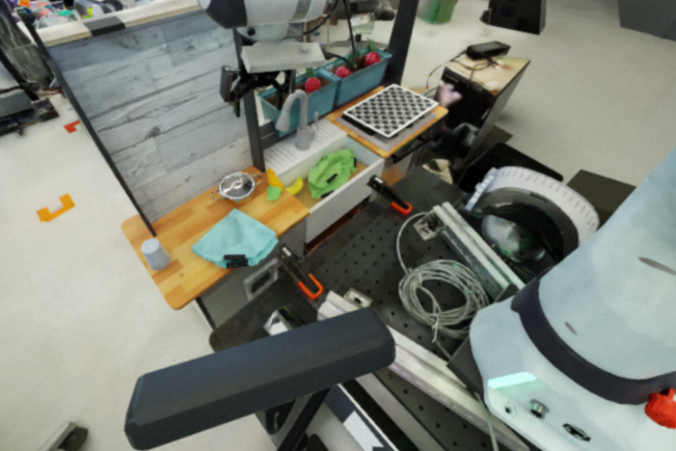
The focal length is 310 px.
The real width of the light blue cloth near (x=236, y=236) is roughly 5.7 inches.
Relative to the camera, the green cloth near (x=328, y=178) sits at a depth of 39.7 inches.
